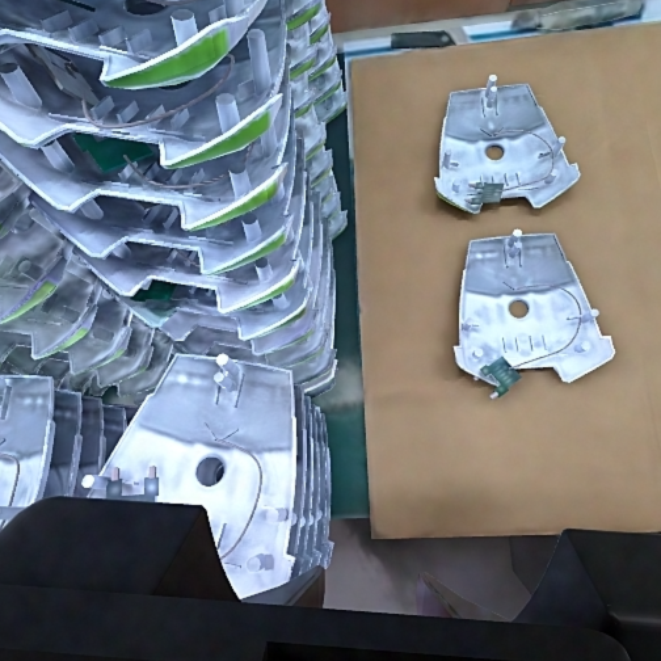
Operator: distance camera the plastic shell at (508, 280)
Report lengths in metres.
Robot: 0.338 metres
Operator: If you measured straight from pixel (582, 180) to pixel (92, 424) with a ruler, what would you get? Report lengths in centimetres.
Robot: 38.9 centimetres
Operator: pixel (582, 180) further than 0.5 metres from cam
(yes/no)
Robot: No
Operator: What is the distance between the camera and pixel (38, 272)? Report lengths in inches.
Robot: 8.0 inches
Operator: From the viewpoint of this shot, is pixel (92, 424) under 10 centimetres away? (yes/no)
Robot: No
